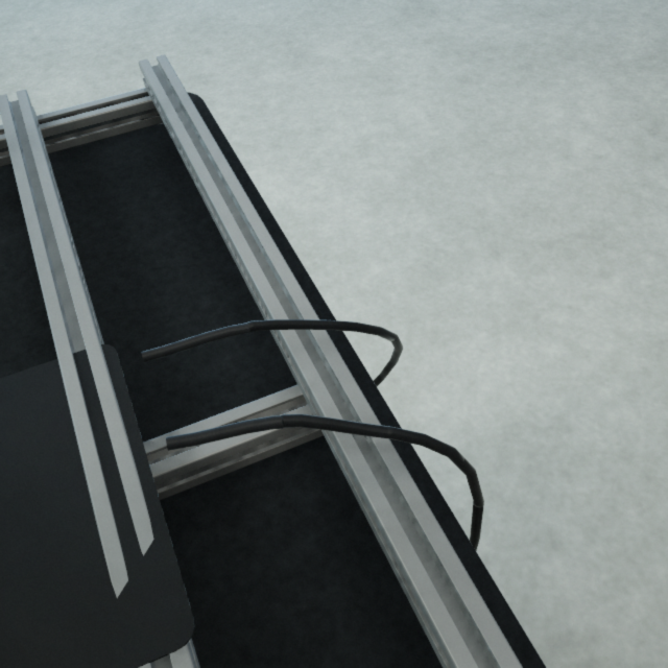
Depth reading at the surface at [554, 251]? 131.9 cm
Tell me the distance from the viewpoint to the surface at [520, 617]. 89.1 cm
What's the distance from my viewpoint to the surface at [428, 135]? 158.0 cm
